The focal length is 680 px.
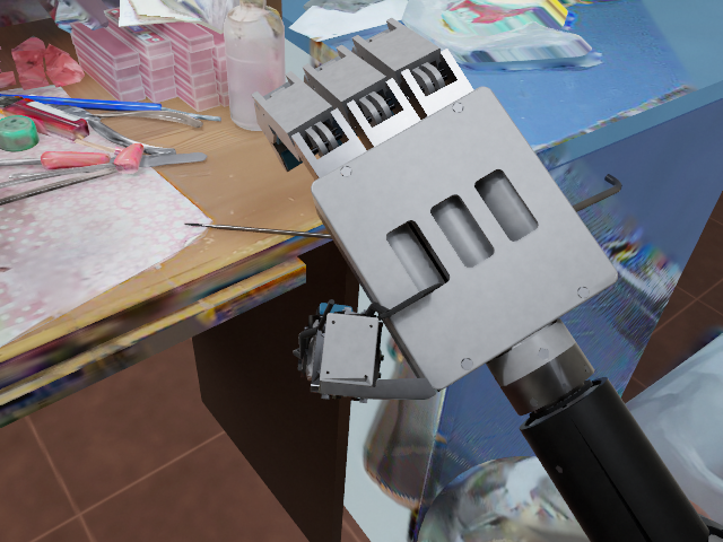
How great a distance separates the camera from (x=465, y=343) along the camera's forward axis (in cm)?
30.1

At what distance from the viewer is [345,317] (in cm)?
29.6

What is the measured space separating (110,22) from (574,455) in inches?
21.27

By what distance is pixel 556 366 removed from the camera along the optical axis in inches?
11.71

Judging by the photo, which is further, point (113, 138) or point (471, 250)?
point (113, 138)

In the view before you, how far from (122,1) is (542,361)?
0.51 m

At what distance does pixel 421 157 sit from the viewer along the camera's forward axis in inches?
12.58

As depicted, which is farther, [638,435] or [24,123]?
[24,123]

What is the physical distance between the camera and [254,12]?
51.9cm

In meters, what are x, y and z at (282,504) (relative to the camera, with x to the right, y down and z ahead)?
(-0.129, 0.383, 1.109)

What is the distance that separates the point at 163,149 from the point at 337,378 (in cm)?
31.5

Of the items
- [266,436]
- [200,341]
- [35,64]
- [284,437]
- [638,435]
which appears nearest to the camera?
[638,435]

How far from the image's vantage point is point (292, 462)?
98.9 cm

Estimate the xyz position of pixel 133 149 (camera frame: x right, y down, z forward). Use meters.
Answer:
(-0.173, -0.092, 0.514)

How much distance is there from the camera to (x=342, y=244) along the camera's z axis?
31.4 cm

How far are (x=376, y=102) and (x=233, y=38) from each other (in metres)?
0.24

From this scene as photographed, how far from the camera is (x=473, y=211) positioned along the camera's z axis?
31.4cm
